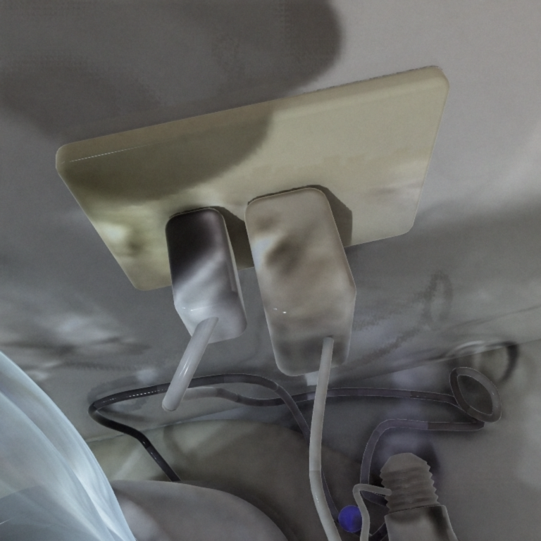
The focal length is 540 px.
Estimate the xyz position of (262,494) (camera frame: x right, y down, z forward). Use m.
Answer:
(-0.005, 0.138, 0.330)

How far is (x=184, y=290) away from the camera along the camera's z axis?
0.146m

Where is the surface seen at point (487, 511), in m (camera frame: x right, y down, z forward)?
(0.129, 0.143, 0.319)

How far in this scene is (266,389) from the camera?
0.340m

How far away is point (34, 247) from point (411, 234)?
13.7 centimetres

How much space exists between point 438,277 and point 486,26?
0.445 ft

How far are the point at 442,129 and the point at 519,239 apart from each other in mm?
96

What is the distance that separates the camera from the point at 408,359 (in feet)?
1.136

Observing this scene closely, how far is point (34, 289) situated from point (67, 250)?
0.027 m

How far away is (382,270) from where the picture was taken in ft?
0.761

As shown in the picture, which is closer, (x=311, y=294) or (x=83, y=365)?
(x=311, y=294)

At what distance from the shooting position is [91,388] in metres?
0.279

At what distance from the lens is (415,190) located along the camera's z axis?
175 millimetres

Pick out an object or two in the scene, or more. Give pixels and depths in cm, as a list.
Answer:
- off-white power plug (318,339): 15.9 cm
- grey power plug (189,240): 15.3 cm

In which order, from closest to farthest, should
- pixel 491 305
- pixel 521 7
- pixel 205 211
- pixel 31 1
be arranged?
pixel 31 1
pixel 521 7
pixel 205 211
pixel 491 305

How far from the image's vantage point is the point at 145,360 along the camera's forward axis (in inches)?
10.33

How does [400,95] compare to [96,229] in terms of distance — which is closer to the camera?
[400,95]

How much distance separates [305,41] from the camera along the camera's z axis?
0.125 m
